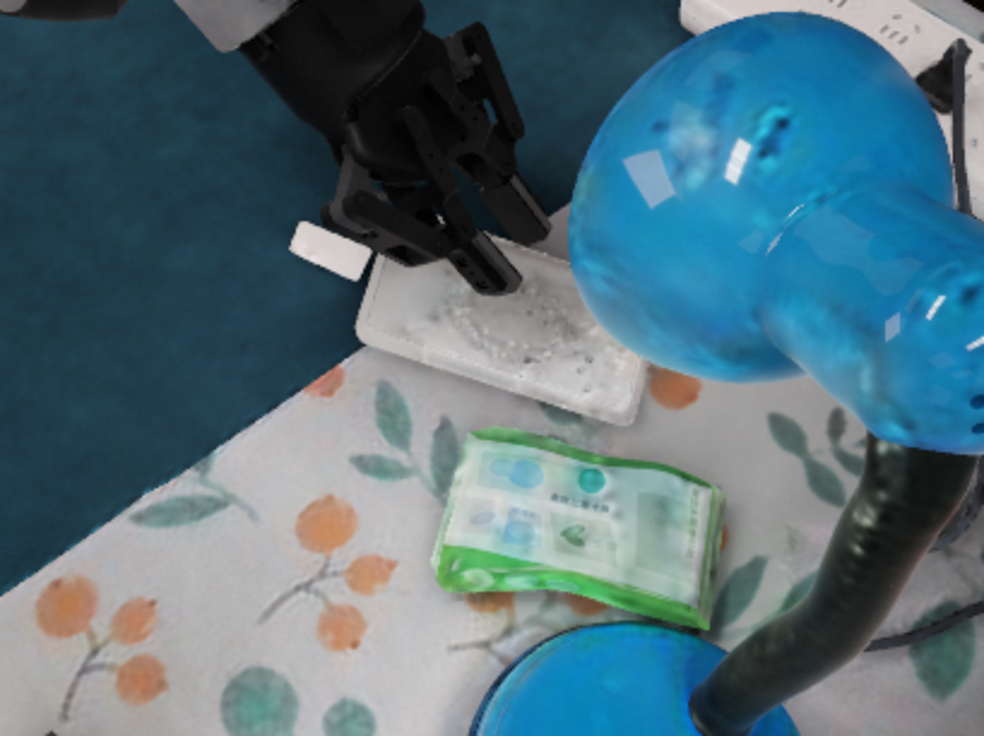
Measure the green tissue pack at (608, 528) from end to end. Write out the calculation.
Real size ≈ 12.5 cm
Opposite edges: (447, 505), (719, 545)
Apparent size = √((719 − 447)² + (545 − 505)²) = 275 px
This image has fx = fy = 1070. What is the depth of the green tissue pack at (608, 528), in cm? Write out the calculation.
Depth = focal length × real size ÷ apparent size = 1070 × 12.5 ÷ 275 = 48.6 cm
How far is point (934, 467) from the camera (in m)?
0.26
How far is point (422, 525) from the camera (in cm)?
51.0
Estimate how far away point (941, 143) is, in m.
0.30
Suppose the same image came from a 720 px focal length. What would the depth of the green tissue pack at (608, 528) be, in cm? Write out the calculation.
Depth = focal length × real size ÷ apparent size = 720 × 12.5 ÷ 275 = 32.7 cm
